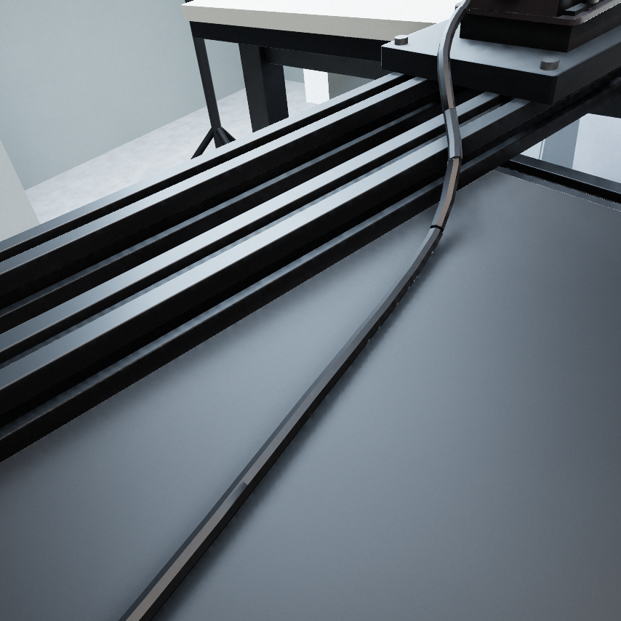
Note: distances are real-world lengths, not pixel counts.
The straight-line distance between the point at [334, 123] and the point at [262, 278] is 5.0 inches.
The point at [374, 348] lies at roughly 8.1 inches from the camera.
The depth at the point at [99, 515] is 6.3 inches.
From the camera's viewpoint, the farther of the point at [203, 529] and the point at [262, 278] is the point at [262, 278].
The range from the camera to the point at [422, 542] is 5.9 inches.
The distance between the camera and the point at [132, 523] comes out to 6.2 inches.
